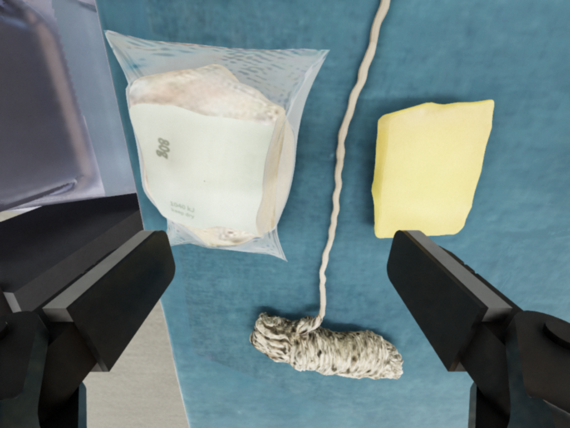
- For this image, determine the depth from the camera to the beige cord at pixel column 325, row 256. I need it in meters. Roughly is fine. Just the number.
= 0.20
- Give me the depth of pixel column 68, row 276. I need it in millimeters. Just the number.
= 285
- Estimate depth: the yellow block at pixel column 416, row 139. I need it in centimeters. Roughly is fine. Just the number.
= 13
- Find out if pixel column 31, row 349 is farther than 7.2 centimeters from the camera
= no
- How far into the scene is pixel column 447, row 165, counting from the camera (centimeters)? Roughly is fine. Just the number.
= 14
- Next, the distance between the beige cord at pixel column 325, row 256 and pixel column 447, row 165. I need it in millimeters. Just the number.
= 117
